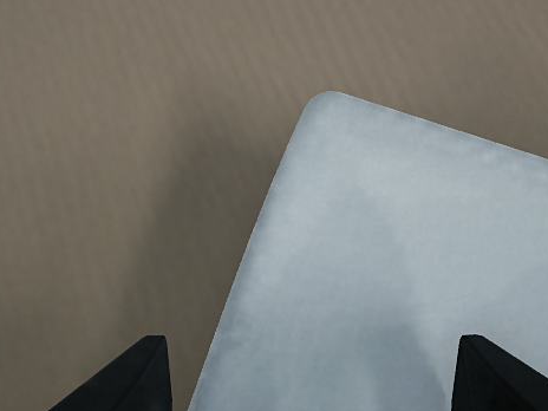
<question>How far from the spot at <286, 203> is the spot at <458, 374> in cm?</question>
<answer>4.0</answer>
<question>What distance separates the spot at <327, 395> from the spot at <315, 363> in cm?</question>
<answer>0.5</answer>
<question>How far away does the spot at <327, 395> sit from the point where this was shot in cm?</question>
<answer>11.3</answer>
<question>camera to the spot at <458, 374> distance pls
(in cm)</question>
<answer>10.2</answer>
